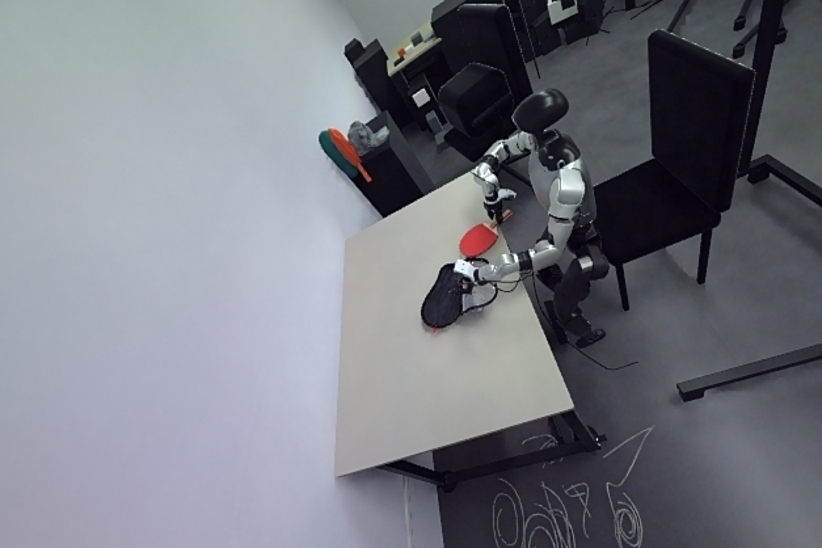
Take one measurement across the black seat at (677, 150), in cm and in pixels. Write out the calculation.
Actual span ~ 103.4 cm
Opposite edges: (623, 309), (712, 51)
Apparent span = sqrt((712 - 623)**2 + (309 - 51)**2) = 273 px
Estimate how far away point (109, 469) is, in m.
0.663
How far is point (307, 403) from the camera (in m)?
1.183
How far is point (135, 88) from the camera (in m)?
1.092
